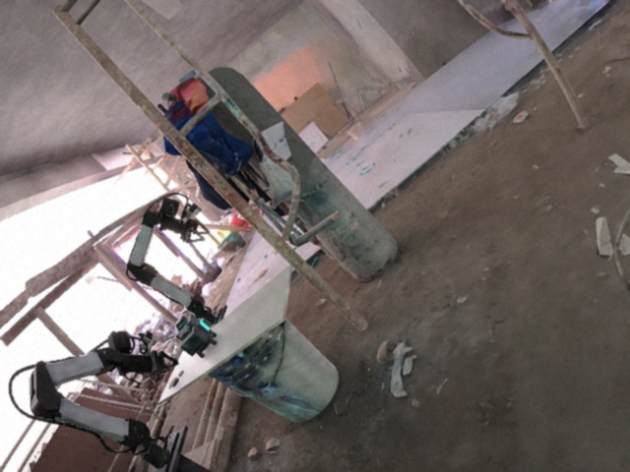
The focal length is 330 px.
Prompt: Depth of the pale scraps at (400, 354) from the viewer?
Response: That's 90.0 centimetres.

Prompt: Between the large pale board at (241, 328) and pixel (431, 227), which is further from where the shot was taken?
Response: It would be pixel (431, 227).

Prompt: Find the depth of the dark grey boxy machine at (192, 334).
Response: Maybe 86.6 centimetres.

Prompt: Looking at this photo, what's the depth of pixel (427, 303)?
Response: It's about 100.2 centimetres away.

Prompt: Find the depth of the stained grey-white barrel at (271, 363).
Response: It's 86.4 centimetres away.

